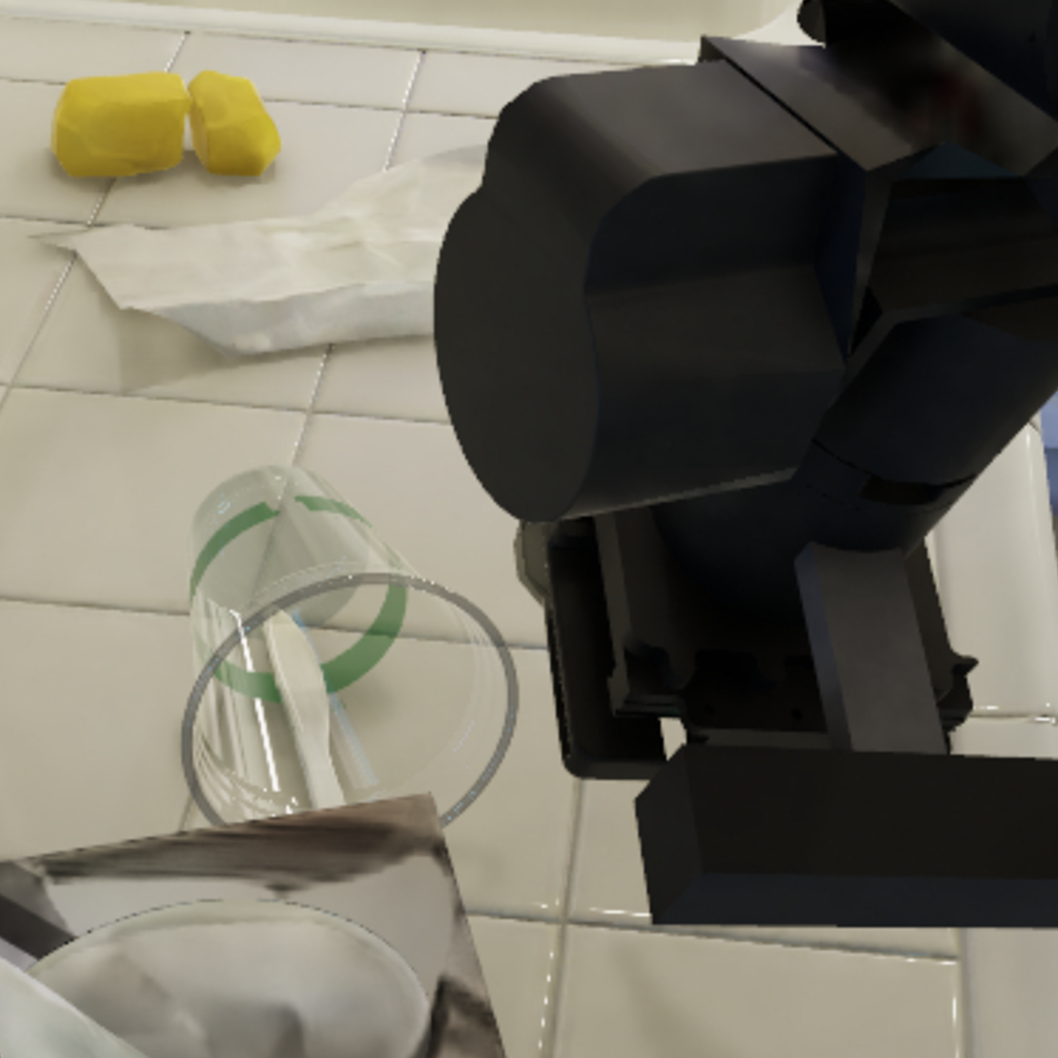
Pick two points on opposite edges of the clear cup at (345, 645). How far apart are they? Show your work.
Physical size ≈ 8.8 cm
Edge pixels: (193, 644), (507, 648)
Apparent size = √((507 - 193)² + (648 - 644)²) = 314 px
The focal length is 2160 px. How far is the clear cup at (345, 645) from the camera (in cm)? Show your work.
Distance = focal length × physical size / apparent size = 2160 × 8.8 / 314 = 60.5 cm
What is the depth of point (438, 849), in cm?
44.9
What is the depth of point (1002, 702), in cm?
67.4
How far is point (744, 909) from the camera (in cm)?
39.6
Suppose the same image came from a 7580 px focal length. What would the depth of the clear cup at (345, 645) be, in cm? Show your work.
Distance = focal length × physical size / apparent size = 7580 × 8.8 / 314 = 212.4 cm
